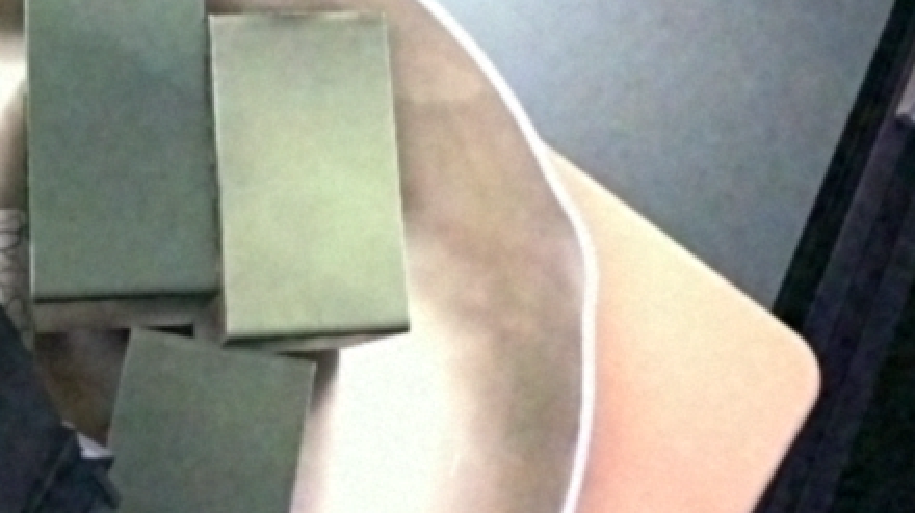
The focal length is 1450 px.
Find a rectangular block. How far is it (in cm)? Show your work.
Position in the image: (346, 256)
Endpoints: (301, 12), (301, 351)
Size in pixels = 351 - 12 = 339 px
Physical size ≈ 3.9 cm
Distance = focal length * physical size / size in pixels = 1450 * 3.9 / 339 = 16.7 cm
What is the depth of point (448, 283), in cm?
19.7
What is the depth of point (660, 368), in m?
0.206
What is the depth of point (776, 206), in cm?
33.6
